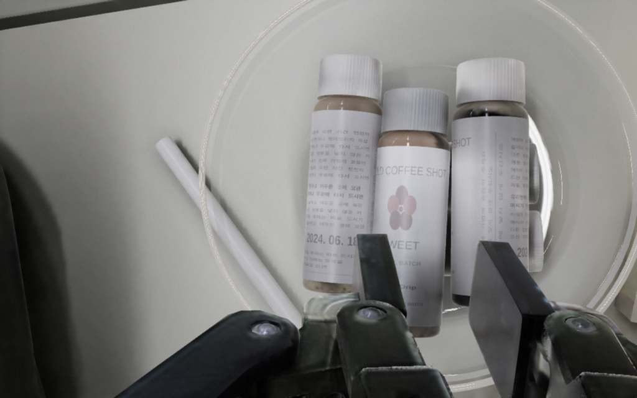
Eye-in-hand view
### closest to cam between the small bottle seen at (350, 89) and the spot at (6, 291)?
small bottle seen at (350, 89)

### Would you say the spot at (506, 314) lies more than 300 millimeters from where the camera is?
no

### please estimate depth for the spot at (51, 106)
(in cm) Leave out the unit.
30.1

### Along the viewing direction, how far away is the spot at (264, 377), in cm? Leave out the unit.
11.1

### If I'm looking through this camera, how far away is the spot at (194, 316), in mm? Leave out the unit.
286

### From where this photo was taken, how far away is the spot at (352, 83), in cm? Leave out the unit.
22.8

